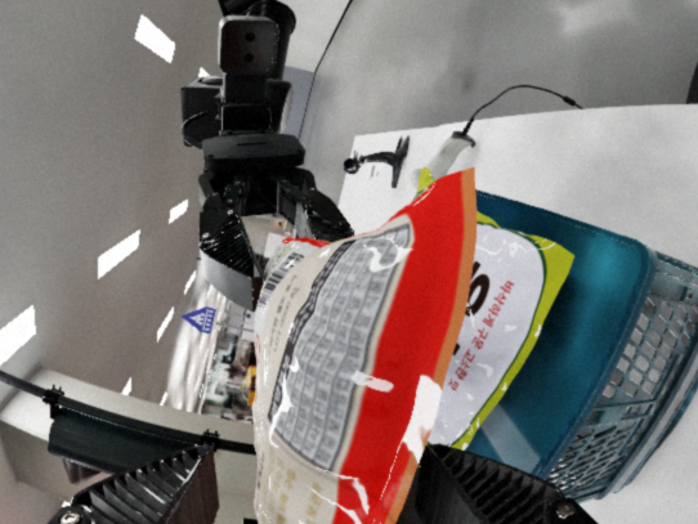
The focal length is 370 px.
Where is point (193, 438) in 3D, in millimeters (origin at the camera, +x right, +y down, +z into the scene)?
(-653, 786, 1405)

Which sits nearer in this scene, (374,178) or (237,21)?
(237,21)

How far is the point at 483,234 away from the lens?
22.9 cm

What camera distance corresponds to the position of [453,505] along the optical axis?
0.079 metres

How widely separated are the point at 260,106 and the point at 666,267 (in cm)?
32.7

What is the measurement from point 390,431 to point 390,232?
47 mm

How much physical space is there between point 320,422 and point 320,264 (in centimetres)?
4.9

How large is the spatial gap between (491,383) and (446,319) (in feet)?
0.526

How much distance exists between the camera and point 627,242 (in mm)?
159

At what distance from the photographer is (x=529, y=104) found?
1575 millimetres

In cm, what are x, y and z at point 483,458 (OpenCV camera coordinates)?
(4.0, 5.7, 9.3)

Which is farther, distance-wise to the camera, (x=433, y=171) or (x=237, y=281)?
(x=433, y=171)

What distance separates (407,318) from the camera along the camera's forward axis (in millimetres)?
79

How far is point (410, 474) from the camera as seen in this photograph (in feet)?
0.216

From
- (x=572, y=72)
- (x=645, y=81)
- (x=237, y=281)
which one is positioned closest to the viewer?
(x=237, y=281)

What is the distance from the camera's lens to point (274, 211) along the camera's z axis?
307 mm

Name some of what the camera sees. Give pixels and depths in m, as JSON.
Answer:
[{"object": "snack bag", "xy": [331, 376], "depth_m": 0.085}, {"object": "white barcode scanner", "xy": [459, 142], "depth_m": 0.637}, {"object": "dark teal crate", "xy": [587, 363], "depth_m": 0.169}, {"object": "black scanner stand", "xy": [399, 161], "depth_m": 1.143}]

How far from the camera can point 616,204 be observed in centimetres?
33.1
